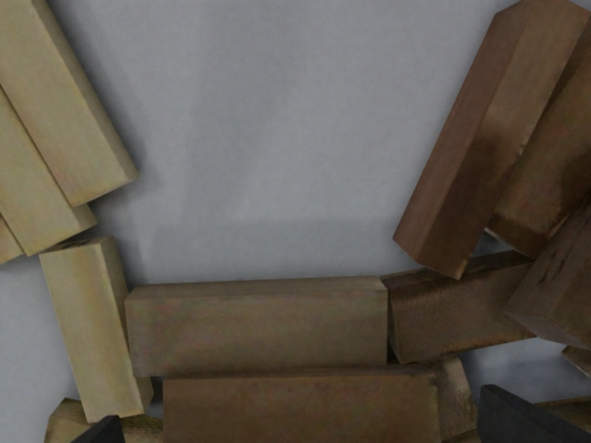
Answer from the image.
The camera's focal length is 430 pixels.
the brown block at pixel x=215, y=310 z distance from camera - 11.5 cm.
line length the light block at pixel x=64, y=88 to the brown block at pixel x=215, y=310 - 6.7 cm.
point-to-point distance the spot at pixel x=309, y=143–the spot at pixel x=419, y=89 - 3.3 cm.
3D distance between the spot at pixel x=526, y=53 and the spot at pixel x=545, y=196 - 3.8 cm.
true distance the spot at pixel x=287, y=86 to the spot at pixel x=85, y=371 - 9.6 cm.
